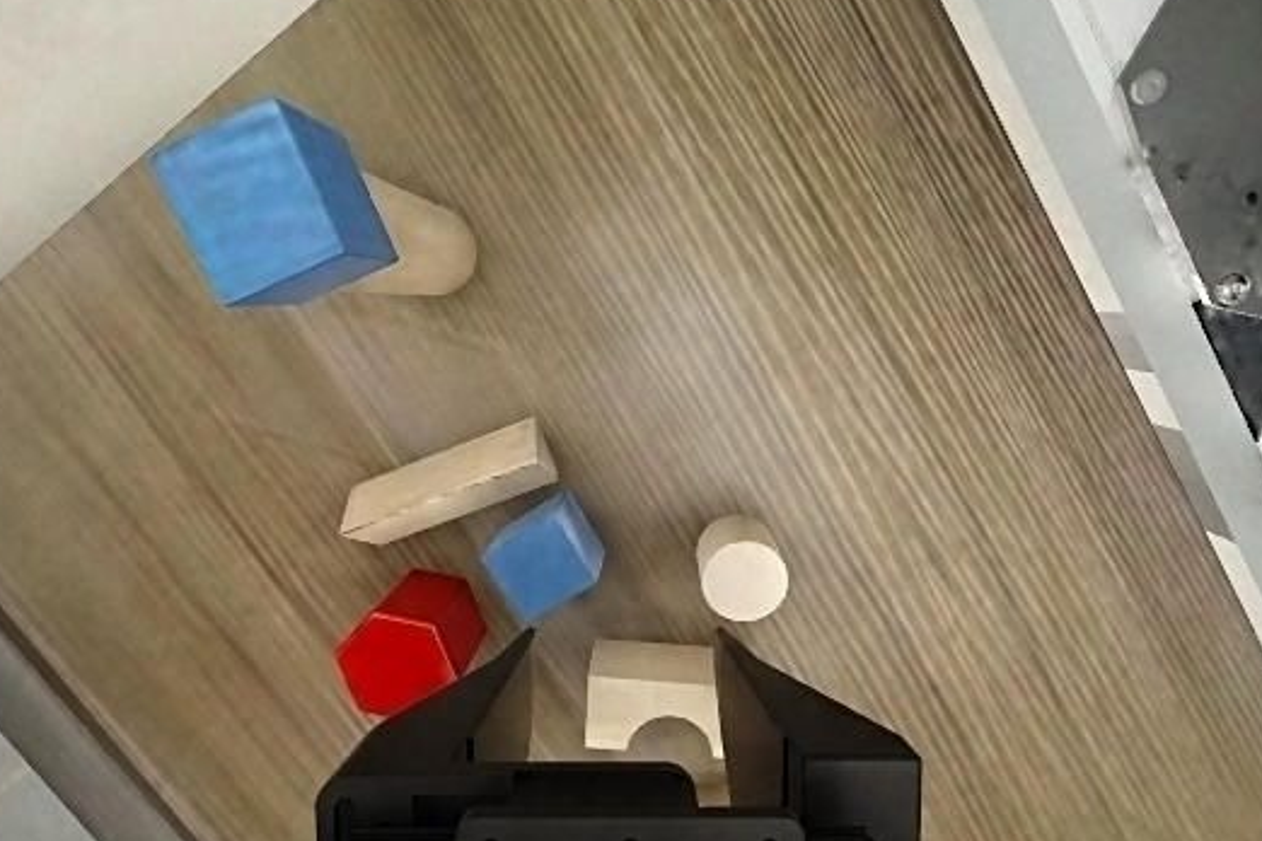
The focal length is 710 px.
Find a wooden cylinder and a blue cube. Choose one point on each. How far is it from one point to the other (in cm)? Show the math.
Wooden cylinder: at (736, 564), depth ≈ 23.6 cm
Blue cube: at (571, 559), depth ≈ 23.7 cm
Offset across the image ≈ 5.4 cm
Depth offset = 23.7 - 23.6 = 0.1 cm
Distance = sqrt(offset across the image^2 + depth offset^2) = sqrt(5.4^2 + 0.1^2) = 5.4 cm
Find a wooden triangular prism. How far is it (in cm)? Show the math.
Position in the image: (494, 477)
Edges: (343, 522), (548, 447)
Apparent span = sqrt((548 - 343)^2 + (522 - 447)^2) = 218 px
Real span ≈ 7.7 cm
Depth = focal length * real span / apparent span = 710 * 7.7 / 218 = 25.1 cm
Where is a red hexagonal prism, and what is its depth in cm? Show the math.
Position in the image: (392, 656)
Edges: (343, 674), (475, 601)
Apparent span = sqrt((475 - 343)^2 + (674 - 601)^2) = 151 px
Real span ≈ 5.2 cm
Depth = focal length * real span / apparent span = 710 * 5.2 / 151 = 24.5 cm
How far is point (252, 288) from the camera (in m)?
0.136
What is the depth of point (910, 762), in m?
0.120
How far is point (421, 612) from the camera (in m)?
0.240
